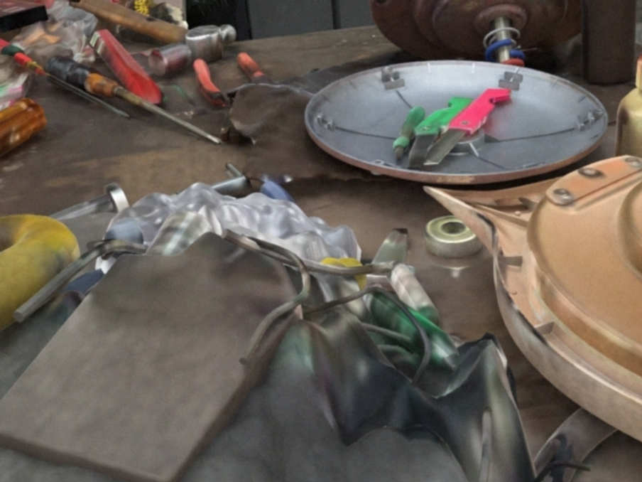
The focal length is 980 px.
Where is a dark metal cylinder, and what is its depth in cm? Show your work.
Position in the image: (604, 34)
Edge pixels: (581, 41), (635, 41)
Size in pixels = 635 - 581 = 54 px
Physical size ≈ 4.1 cm
Distance from the camera = focal length * physical size / size in pixels = 980 * 4.1 / 54 = 74.4 cm
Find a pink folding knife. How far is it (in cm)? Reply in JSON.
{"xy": [463, 125], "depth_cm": 66.6}
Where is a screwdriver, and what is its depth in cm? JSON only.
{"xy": [74, 75], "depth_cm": 81.7}
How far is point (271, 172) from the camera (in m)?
0.624
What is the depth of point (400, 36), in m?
0.834
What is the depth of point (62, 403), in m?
0.308
